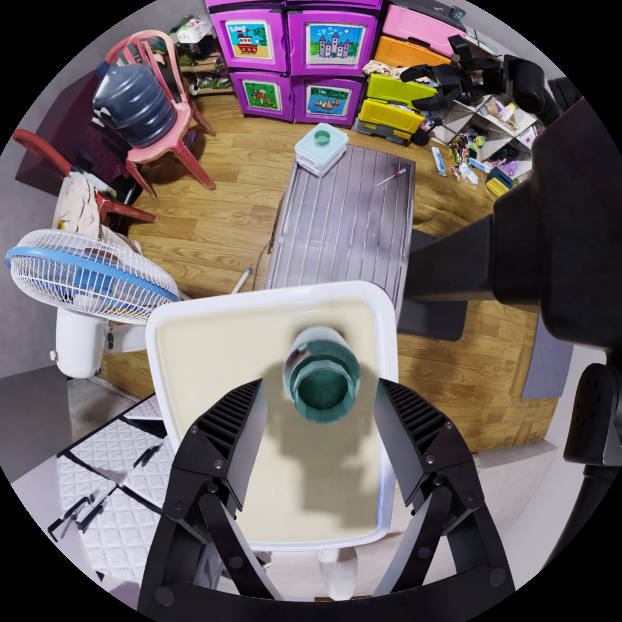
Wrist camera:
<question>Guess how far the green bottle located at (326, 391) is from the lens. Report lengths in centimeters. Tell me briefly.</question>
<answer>14.0 cm from the camera.</answer>
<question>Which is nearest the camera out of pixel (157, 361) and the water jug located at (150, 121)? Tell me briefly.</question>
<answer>Going with pixel (157, 361).</answer>
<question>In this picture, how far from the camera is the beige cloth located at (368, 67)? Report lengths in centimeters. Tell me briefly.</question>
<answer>64.1 cm.</answer>
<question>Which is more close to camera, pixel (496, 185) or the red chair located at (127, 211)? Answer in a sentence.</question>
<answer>I'd say the red chair located at (127, 211).</answer>
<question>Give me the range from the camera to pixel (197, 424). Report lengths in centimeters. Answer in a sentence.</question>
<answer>Pixel (197, 424) sits about 8.5 cm away.</answer>
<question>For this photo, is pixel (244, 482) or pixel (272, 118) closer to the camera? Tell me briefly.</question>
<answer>Pixel (244, 482), I think.</answer>
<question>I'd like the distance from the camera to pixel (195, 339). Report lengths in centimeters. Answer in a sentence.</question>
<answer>I'd say 23.0 cm.</answer>
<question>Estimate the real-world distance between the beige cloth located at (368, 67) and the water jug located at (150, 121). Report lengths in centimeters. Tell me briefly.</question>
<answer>Approximately 96.2 cm.</answer>
